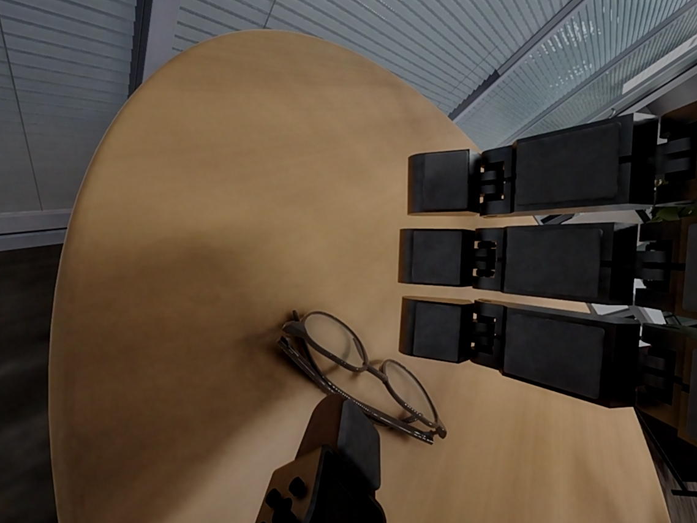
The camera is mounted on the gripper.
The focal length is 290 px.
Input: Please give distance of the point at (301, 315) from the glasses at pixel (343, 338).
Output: 0.04 meters
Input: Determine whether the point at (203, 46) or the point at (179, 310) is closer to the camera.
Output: the point at (179, 310)
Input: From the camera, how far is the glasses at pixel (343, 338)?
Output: 0.22 meters
